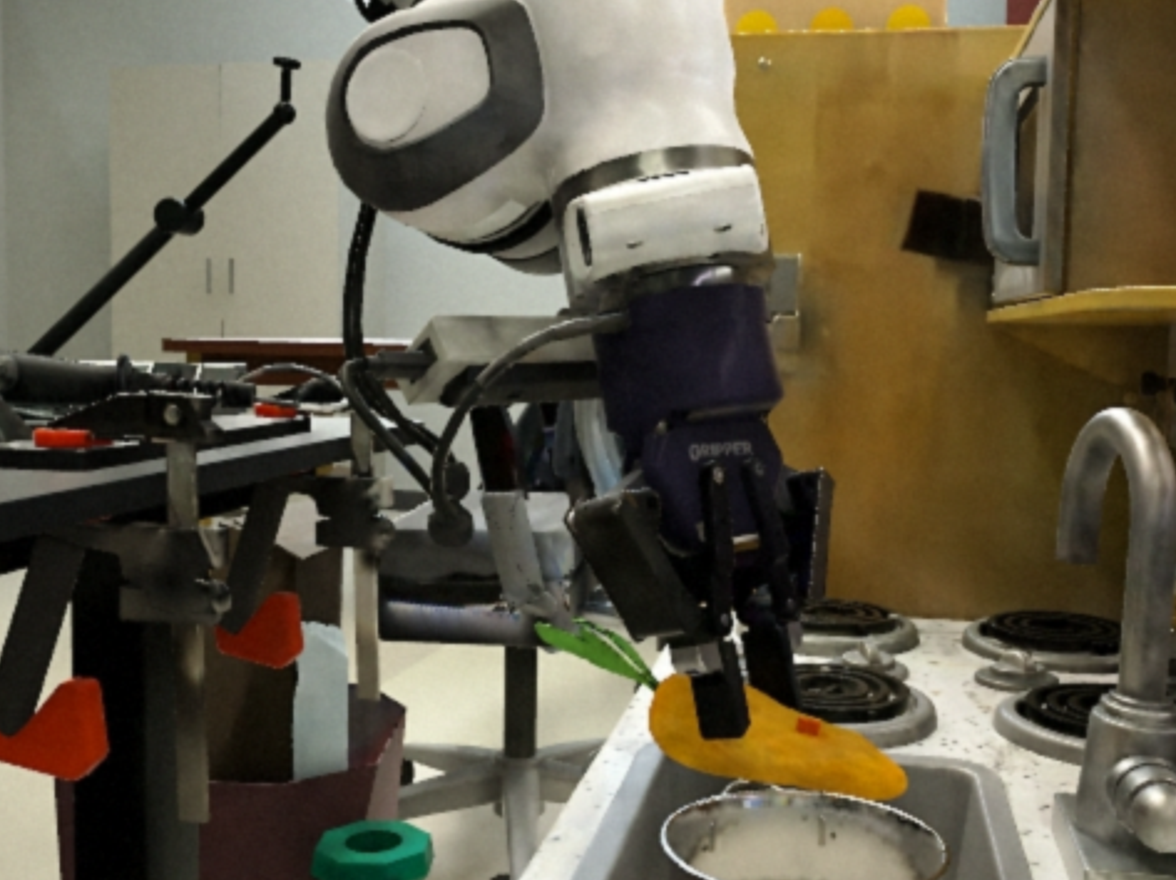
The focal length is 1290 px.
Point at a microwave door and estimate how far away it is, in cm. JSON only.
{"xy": [1020, 239], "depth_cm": 71.5}
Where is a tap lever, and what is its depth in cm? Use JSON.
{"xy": [1159, 806], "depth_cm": 48.9}
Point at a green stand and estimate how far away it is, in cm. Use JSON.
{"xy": [389, 868], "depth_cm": 139.7}
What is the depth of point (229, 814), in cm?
148.0
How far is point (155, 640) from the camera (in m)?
0.873
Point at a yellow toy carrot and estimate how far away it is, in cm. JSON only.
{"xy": [871, 774], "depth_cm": 47.2}
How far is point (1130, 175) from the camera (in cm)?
68.2
